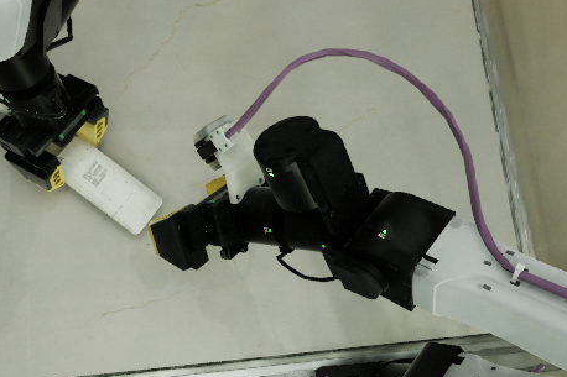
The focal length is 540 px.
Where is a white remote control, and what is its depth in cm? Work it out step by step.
Position in the image: (104, 187)
Endpoints: (61, 151), (126, 200)
Size in the image = sqrt((126 - 61)**2 + (200 - 151)**2) = 81 px
Real size ~ 9.4 cm
Depth = focal length * real size / size in the image = 540 * 9.4 / 81 = 62.7 cm
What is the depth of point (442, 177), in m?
0.78
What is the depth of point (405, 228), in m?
0.41
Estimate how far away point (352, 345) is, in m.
0.69
